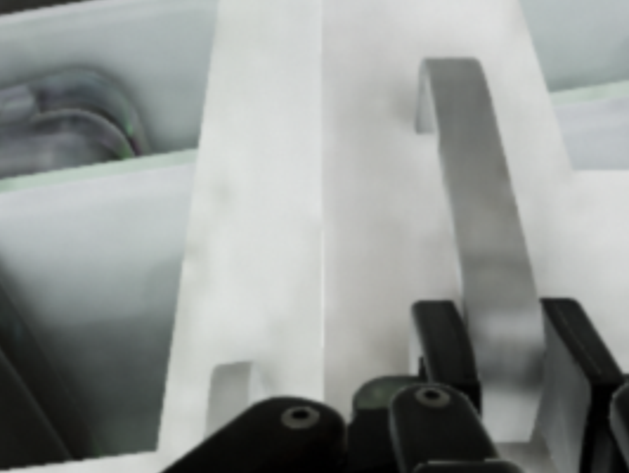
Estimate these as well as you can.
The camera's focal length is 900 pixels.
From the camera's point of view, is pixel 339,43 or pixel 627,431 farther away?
Pixel 339,43 is the more distant one.

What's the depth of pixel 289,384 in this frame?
Around 31.6 cm.

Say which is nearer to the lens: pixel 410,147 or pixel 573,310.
Pixel 573,310, I think.

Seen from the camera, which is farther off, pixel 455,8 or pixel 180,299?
Pixel 180,299 is further.

